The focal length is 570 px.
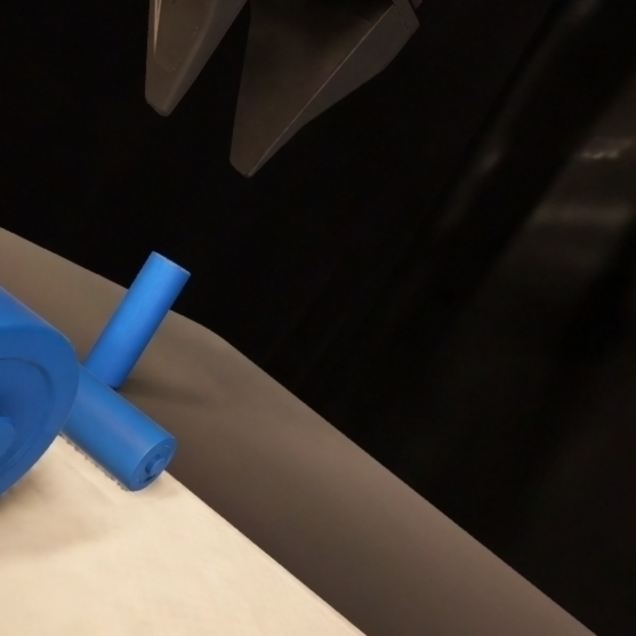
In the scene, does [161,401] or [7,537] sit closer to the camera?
[7,537]

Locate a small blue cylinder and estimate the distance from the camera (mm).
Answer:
[119,359], 199 mm

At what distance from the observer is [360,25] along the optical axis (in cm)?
20.2

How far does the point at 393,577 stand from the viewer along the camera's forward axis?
0.192m

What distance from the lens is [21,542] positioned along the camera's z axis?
0.286 feet

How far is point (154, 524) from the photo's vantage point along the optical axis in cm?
11.7

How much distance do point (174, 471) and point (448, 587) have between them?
0.120 meters

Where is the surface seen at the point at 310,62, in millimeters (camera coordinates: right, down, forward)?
(-3, -94, 209)

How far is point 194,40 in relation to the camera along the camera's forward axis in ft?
0.544

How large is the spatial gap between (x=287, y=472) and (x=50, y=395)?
0.164 meters

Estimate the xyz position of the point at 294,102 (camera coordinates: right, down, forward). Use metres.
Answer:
(-0.009, -0.079, 0.207)

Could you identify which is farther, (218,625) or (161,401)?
(161,401)

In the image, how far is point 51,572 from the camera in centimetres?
8.5

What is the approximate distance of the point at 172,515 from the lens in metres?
0.125

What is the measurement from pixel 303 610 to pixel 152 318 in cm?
11.6

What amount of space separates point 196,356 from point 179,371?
69mm

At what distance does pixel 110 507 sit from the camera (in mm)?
112

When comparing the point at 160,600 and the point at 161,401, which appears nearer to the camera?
the point at 160,600
